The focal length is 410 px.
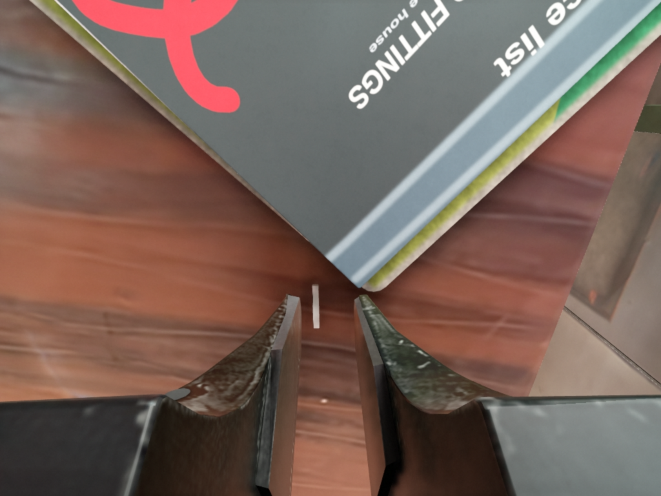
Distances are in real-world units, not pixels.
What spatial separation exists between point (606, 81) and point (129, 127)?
155 millimetres

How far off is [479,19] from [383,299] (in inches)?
3.90

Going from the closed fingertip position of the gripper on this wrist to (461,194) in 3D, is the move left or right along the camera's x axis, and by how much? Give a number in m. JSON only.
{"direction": "right", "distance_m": 0.046}

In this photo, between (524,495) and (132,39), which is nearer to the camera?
(524,495)

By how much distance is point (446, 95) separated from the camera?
0.400 ft

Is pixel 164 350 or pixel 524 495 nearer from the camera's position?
pixel 524 495

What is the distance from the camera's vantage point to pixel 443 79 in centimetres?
12.0

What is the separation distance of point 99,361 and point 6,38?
12.0 centimetres

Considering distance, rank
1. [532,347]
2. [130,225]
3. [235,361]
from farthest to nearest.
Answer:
[532,347], [130,225], [235,361]

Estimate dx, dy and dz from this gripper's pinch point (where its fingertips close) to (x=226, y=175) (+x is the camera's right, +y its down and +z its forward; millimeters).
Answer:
(-35, -42, 1)

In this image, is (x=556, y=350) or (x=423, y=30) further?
(x=556, y=350)

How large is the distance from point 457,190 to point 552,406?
0.343ft

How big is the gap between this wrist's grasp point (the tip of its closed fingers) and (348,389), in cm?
5.6

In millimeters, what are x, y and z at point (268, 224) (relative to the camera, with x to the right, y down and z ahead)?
(-23, -9, 151)

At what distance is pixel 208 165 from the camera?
144 millimetres

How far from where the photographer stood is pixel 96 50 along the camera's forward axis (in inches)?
4.78

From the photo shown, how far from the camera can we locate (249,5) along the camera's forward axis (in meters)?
0.113

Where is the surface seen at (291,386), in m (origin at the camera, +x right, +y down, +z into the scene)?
(-0.011, 0.039, 0.116)

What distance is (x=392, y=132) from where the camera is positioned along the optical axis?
125 mm

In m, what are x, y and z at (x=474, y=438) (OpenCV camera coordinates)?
(0.013, 0.017, 0.037)

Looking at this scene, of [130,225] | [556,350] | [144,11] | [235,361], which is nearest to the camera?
[235,361]

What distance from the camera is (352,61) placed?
11.8cm

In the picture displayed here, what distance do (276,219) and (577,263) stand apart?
117mm

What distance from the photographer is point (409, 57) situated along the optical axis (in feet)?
0.388

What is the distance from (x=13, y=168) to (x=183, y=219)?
0.195 feet

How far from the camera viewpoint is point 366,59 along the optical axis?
11.8 cm

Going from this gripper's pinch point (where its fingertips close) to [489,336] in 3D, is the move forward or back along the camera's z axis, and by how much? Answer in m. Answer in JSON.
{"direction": "forward", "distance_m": 0.025}
